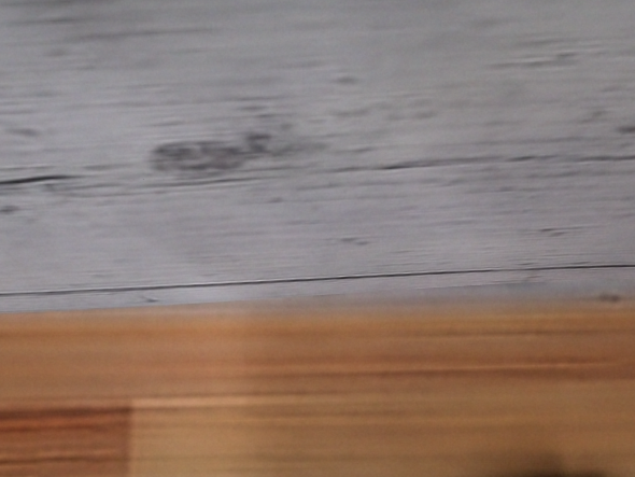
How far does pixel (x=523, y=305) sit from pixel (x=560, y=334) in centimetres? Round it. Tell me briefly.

I get 1 cm.

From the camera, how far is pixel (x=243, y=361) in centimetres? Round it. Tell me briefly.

Around 17 cm.

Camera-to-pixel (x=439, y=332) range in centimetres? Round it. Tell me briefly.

Looks like 17 cm.

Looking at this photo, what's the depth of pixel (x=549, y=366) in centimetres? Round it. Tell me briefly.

It's 17 cm away.

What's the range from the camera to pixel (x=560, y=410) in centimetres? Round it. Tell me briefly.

It's 17 cm away.

